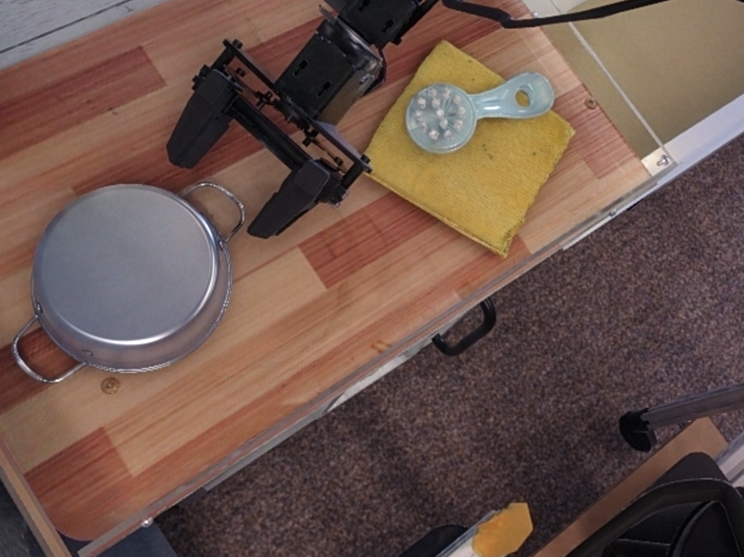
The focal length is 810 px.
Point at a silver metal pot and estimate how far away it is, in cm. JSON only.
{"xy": [101, 259], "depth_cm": 39.0}
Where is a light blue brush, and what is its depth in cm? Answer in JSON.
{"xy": [443, 112], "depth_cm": 45.6}
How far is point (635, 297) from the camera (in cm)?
108.8
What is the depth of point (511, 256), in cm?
47.9
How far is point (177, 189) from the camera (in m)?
0.44
